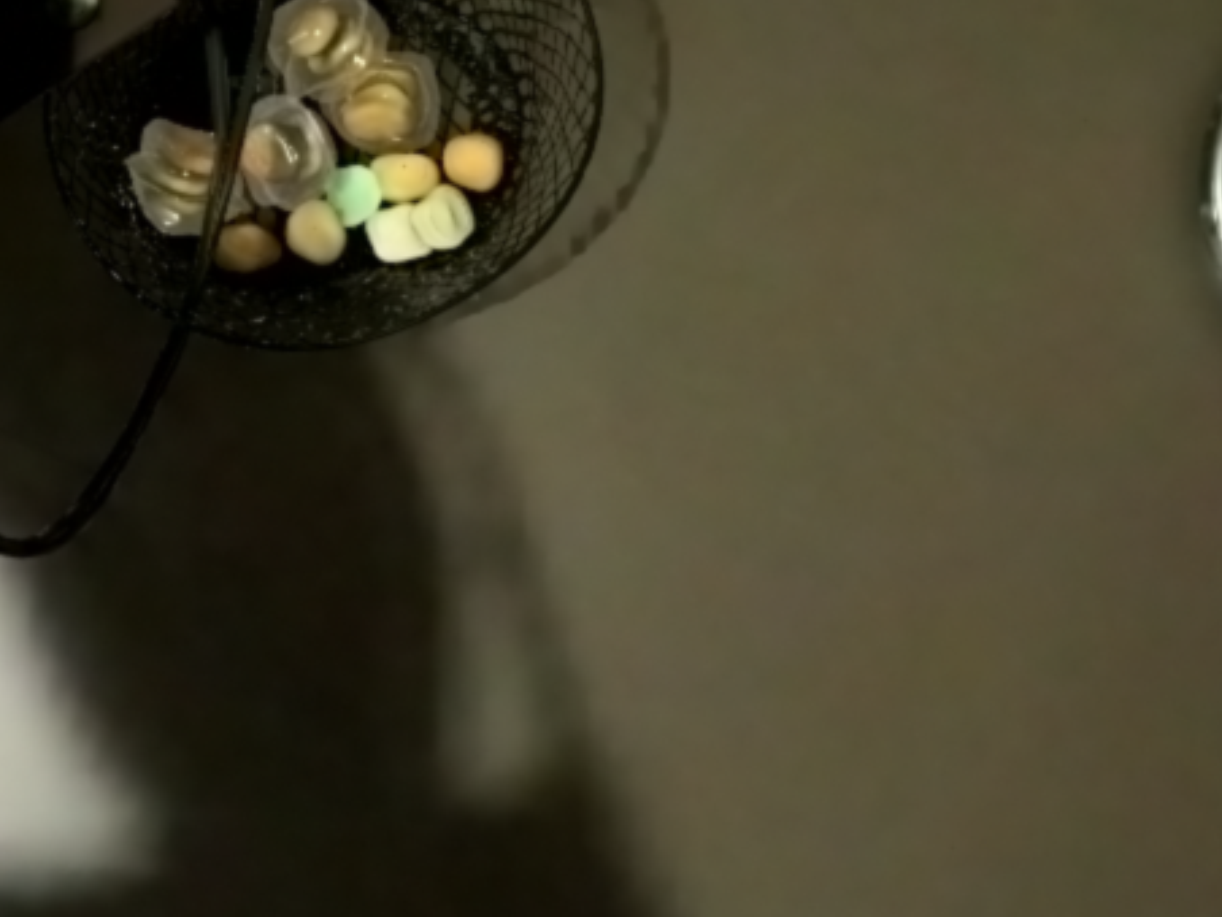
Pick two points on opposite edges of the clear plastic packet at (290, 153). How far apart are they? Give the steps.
True size ~ 4.2 cm
Edge pixels: (279, 207), (302, 103)
Size in pixels = sqrt((302 - 279)**2 + (207 - 103)**2) = 107 px
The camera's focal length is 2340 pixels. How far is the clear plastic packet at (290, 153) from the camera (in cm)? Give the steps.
Distance from the camera = focal length * true size / size in pixels = 2340 * 4.2 / 107 = 91.9 cm
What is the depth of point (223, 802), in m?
0.899
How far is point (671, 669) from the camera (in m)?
0.932
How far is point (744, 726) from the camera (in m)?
0.934
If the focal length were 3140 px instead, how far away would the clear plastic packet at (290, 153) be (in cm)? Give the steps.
Distance from the camera = focal length * true size / size in pixels = 3140 * 4.2 / 107 = 123.3 cm
